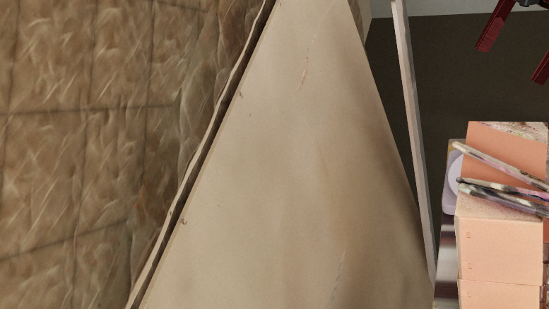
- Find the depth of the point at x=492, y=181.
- The point at x=492, y=181 sits about 1.0 m away.
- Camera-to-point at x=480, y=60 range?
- It's roughly 2.7 m from the lens.
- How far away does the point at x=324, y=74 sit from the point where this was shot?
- It's 1.4 m away.
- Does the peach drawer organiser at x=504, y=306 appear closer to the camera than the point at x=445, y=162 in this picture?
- Yes
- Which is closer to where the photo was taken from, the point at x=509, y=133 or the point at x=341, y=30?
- That would be the point at x=509, y=133.
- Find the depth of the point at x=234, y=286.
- About 1.0 m from the camera.
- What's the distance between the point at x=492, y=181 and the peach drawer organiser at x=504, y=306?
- I get 0.2 m.
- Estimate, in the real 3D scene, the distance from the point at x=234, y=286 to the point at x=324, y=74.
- Roughly 0.5 m.
